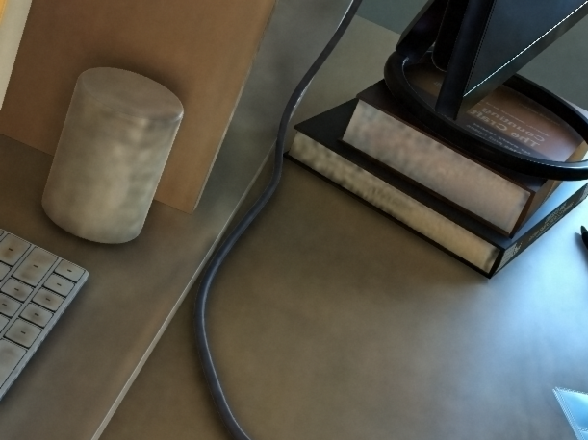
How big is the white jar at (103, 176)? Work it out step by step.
Real size ≈ 10.7 cm
Opposite edges: (83, 238), (138, 74)
Apparent size = √((138 - 83)² + (238 - 74)²) = 173 px
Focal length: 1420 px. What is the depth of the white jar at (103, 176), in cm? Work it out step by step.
Depth = focal length × real size / apparent size = 1420 × 10.7 / 173 = 87.8 cm
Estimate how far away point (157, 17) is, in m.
0.892
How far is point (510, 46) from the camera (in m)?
0.962
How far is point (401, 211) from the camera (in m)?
1.101
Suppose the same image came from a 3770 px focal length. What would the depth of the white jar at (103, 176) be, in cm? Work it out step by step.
Depth = focal length × real size / apparent size = 3770 × 10.7 / 173 = 233.2 cm
